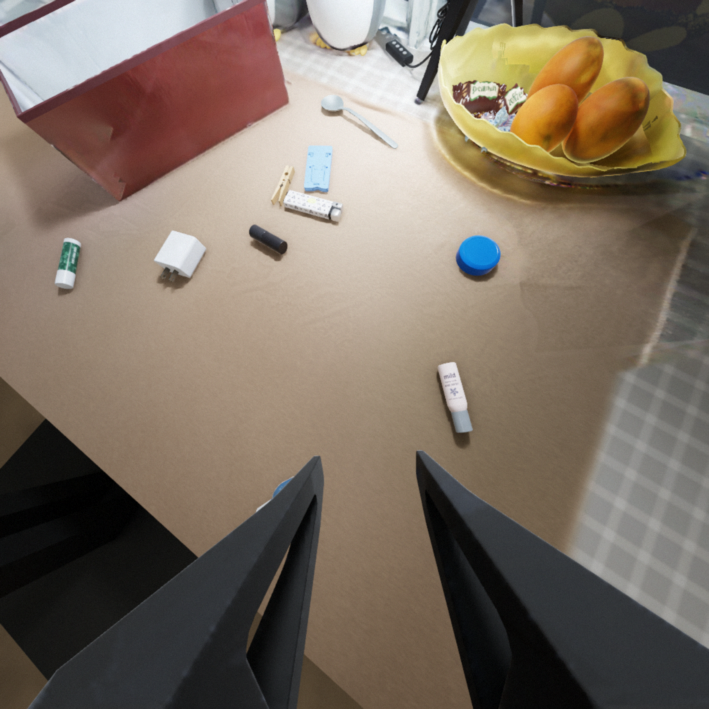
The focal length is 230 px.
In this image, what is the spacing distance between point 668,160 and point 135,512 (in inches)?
44.52

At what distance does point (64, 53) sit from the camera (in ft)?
1.073

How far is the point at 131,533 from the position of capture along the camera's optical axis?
54.9 centimetres

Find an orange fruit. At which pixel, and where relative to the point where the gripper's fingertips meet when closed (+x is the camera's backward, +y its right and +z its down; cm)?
(604, 132), offset (-17.2, 29.0, -31.1)

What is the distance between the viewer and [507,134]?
27.6 centimetres

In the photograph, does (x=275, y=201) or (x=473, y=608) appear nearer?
(x=473, y=608)

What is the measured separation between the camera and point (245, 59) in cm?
31.2

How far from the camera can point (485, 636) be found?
0.202 feet

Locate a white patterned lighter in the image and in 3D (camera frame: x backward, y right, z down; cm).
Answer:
(331, 210), at (-31.4, -3.1, -19.5)

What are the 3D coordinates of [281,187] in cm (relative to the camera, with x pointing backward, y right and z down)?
(-32.9, -10.4, -23.7)

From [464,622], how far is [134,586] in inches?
32.79

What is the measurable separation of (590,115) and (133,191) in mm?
616

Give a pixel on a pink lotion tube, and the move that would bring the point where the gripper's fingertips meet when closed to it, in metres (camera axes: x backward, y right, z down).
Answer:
(447, 374), offset (-0.145, 0.093, -0.027)

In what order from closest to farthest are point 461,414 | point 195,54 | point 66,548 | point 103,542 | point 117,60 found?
1. point 461,414
2. point 195,54
3. point 117,60
4. point 66,548
5. point 103,542

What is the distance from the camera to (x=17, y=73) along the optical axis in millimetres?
318

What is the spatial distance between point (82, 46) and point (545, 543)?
27.63 inches

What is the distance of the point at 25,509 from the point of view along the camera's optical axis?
429 mm

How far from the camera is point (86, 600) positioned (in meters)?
0.521

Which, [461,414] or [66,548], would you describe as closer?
[461,414]

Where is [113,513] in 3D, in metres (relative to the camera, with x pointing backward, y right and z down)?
(-0.515, -0.537, 0.353)
